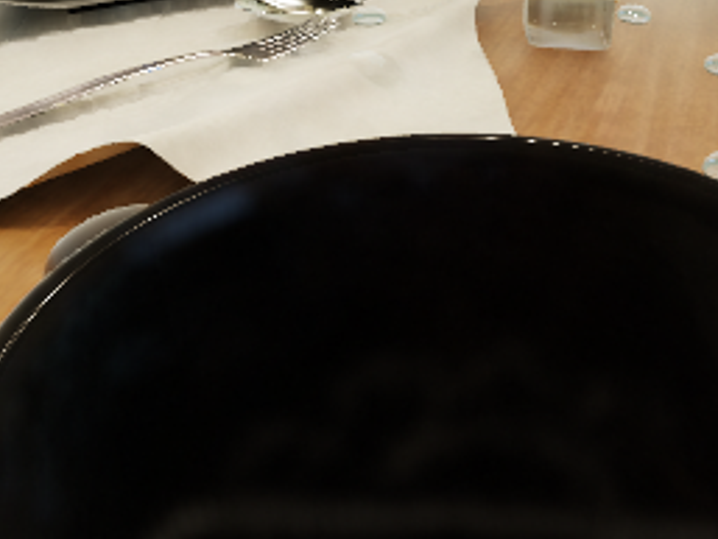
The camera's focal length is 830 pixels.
Operator: Compute the norm of the vector from the surface at [504, 400] to the surface at [417, 213]. (Unit: metres) Tell me briefly.
Robot: It's about 0.03 m.
Operator: Let me know the depth of the surface at [417, 213]. (Unit: metres) Tell me briefly.
Robot: Somewhere near 0.09 m.
Operator: How far back from the lens is the surface at [317, 180]? (Unit: metres) Tell me briefly.
Robot: That's 0.09 m.
